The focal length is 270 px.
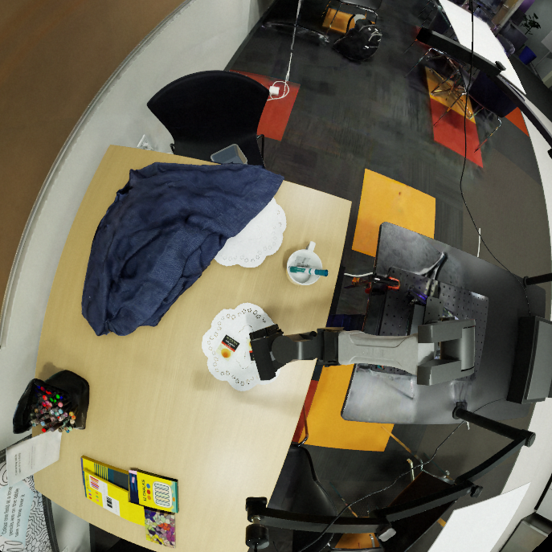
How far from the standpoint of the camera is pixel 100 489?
58.0 cm

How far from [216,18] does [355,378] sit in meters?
2.024

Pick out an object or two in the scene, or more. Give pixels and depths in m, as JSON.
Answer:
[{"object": "tea packet", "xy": [227, 351], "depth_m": 0.731}, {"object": "dark blue cloth", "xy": [141, 278], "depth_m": 0.653}, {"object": "yellow box", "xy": [161, 496], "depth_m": 0.620}, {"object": "white doily", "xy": [237, 325], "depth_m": 0.749}, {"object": "colourful booklet", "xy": [159, 523], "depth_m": 0.595}]

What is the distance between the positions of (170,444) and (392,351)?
0.703 metres

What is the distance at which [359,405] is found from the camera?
68.5cm

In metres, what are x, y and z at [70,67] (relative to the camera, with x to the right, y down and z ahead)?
(-0.597, -0.602, 0.446)

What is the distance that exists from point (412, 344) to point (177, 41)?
1534 mm

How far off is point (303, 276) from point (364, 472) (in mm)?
1551

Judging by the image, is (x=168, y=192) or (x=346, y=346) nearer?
(x=346, y=346)

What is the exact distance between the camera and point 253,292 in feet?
2.522

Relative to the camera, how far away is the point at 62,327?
0.684 m

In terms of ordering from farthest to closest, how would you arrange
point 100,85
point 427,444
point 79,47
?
1. point 427,444
2. point 100,85
3. point 79,47

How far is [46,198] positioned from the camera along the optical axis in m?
0.605

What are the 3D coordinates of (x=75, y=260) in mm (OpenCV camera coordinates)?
(-667, -44, 721)

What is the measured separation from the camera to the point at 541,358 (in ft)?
2.177

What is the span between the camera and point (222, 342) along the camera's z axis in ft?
2.405

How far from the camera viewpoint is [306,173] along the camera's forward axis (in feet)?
5.397
